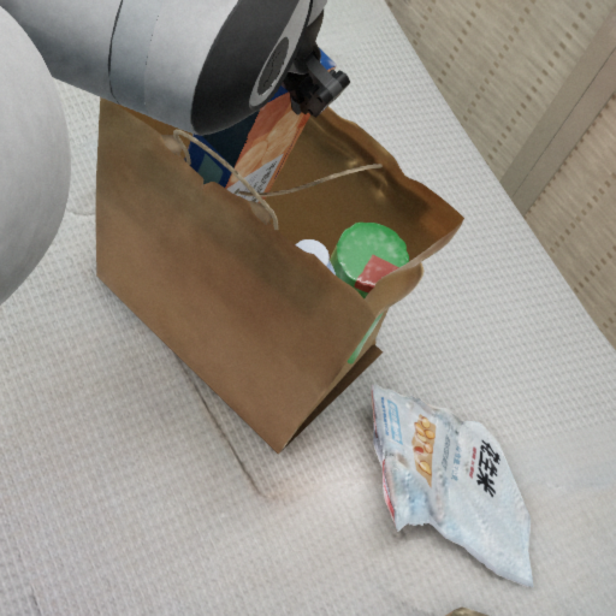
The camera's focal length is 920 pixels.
- true distance point [197, 431] to the snack packet at [426, 483]: 9.3 inches
- point [63, 256] → point [455, 356] length: 17.6 inches
- Euclidean point [73, 513]–point [602, 379]: 23.6 inches
- estimated depth of point [278, 154]: 32.3 inches
- the snack packet at [426, 483]/point [23, 147] farther from lens: the snack packet at [426, 483]
